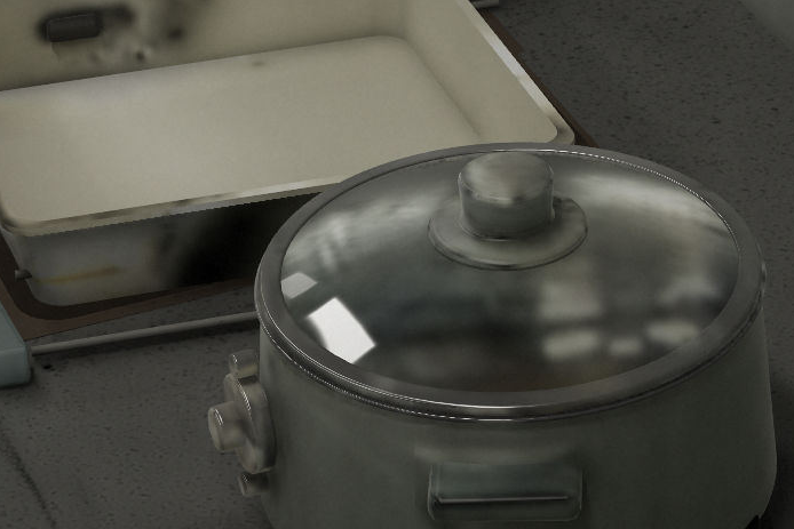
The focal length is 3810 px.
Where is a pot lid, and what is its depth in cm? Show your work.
Position in the image: (379, 277)
Endpoints: (258, 278), (761, 278)
Size in pixels = 761 - 258 = 503 px
True size ~ 23.2 cm
Distance = focal length * true size / size in pixels = 3810 * 23.2 / 503 = 175.7 cm
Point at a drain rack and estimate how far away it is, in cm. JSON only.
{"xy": [277, 58], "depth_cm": 222.6}
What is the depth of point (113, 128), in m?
2.163
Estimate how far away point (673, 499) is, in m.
1.710
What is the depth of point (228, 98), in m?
2.187
